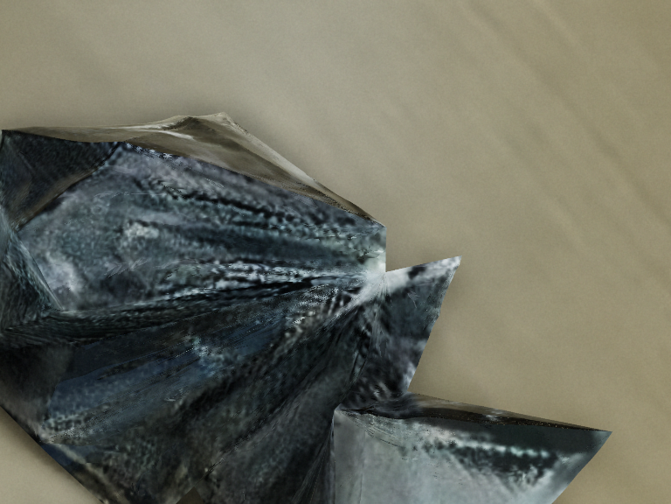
pixel (531, 352) camera depth - 466 mm.
3D dist pixel (531, 352) to pixel (566, 222) - 27 mm.
camera-to-pixel (660, 105) distance - 486 mm.
camera depth of pixel (570, 171) - 481 mm.
